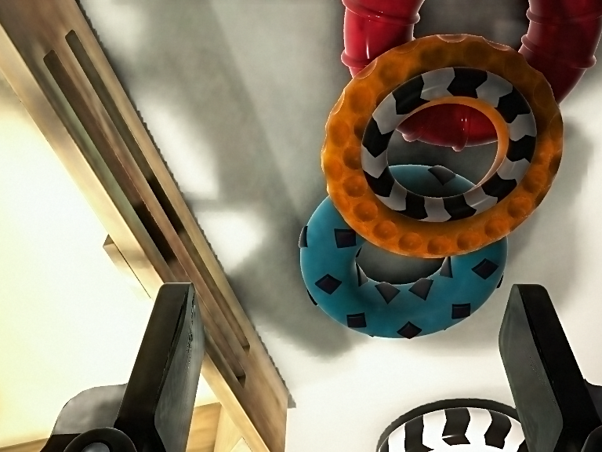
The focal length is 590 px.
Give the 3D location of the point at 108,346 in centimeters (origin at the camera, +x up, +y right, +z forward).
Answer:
(-6.6, -10.6, 33.4)

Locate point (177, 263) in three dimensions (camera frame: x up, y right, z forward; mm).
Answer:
(-16, -53, 258)

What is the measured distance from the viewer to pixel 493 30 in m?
0.229

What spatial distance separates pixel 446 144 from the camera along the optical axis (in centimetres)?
23.4

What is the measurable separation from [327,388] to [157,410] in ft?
0.863

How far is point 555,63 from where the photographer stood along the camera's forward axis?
0.210 metres

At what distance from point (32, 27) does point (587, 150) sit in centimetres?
22.4

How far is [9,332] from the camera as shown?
329 mm

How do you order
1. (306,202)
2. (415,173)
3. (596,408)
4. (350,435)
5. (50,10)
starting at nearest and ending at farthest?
(596,408) → (50,10) → (415,173) → (306,202) → (350,435)

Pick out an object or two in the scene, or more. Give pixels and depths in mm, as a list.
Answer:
- blue ring (321,248): 261 mm

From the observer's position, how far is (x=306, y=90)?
0.246 meters

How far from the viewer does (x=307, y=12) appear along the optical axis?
22.8cm

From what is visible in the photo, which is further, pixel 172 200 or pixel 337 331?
pixel 337 331

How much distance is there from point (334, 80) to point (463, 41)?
0.064 meters

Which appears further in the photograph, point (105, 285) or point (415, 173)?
point (105, 285)

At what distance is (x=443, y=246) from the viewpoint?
0.231 meters

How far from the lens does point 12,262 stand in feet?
0.983

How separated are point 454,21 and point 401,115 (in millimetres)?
63
